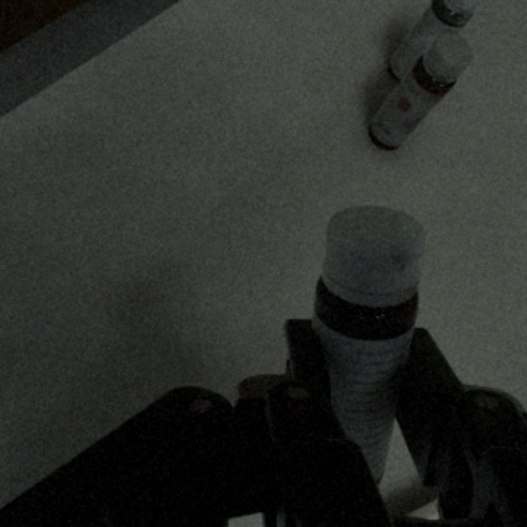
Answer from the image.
[request] Let me know whether the small bottle seen at column 419, row 106 exceeds 0.4 inches in width. Return JSON.
[reply] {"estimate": true}
[request] What's the range from the camera to the small bottle seen at column 419, row 106 in inches? Return JSON.
[reply] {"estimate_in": 14.3}
